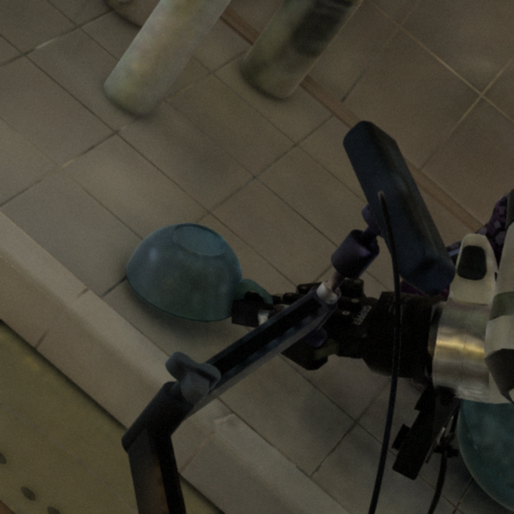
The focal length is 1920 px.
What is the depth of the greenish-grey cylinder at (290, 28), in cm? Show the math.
True size ≈ 6.5 cm
Edge pixels: (273, 15), (322, 53)
Apparent size = √((322 − 273)² + (53 − 15)²) = 62 px
Distance = focal length × true size ÷ apparent size = 1920 × 6.5 ÷ 62 = 201.3 cm
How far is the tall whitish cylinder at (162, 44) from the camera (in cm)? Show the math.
True size ≈ 5.3 cm
Edge pixels: (140, 29), (187, 62)
Apparent size = √((187 − 140)² + (62 − 29)²) = 57 px
Distance = focal length × true size ÷ apparent size = 1920 × 5.3 ÷ 57 = 178.5 cm
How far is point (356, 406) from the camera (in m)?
1.68
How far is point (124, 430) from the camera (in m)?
1.57
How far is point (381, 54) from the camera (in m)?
2.04
